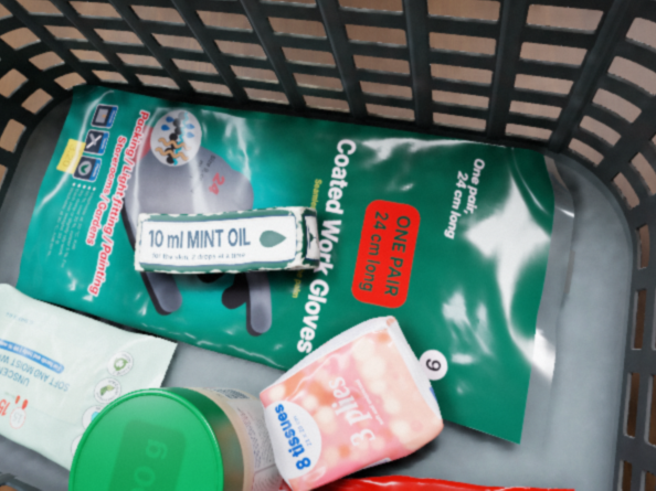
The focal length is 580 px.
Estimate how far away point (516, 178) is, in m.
0.29
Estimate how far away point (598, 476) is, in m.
0.25
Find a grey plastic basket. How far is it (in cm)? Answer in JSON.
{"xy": [588, 426], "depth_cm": 26.4}
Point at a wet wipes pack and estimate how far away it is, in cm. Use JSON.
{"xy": [77, 365], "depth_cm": 31.0}
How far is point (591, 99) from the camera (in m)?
0.24
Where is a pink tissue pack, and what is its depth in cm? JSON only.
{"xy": [359, 370], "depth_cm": 26.4}
